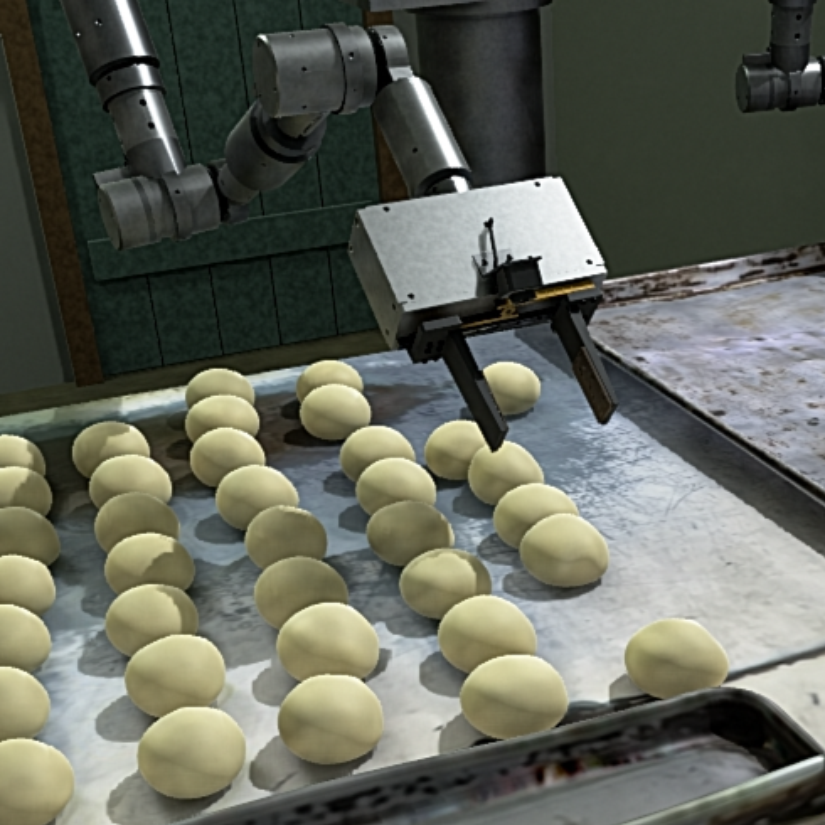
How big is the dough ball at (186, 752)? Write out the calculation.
Physical size ≈ 5.6 cm
Endpoints: (138, 752), (245, 752)
Size in pixels = 245 − 138 = 107 px
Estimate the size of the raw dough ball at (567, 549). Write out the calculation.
Physical size ≈ 5.9 cm
Endpoints: (520, 549), (607, 549)
Size in pixels = 607 − 520 = 87 px
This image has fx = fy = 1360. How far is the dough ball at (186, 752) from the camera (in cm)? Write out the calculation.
Distance from the camera = focal length × physical size / size in pixels = 1360 × 5.6 / 107 = 71.2 cm
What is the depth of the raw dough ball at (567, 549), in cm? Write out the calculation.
Distance from the camera = focal length × physical size / size in pixels = 1360 × 5.9 / 87 = 92.2 cm
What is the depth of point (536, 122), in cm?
150.5
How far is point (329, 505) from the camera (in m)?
1.044
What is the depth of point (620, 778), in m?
0.722
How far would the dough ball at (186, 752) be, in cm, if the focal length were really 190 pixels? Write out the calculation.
Distance from the camera = focal length × physical size / size in pixels = 190 × 5.6 / 107 = 9.9 cm
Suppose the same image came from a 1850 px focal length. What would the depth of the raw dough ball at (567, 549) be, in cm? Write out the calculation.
Distance from the camera = focal length × physical size / size in pixels = 1850 × 5.9 / 87 = 125.5 cm
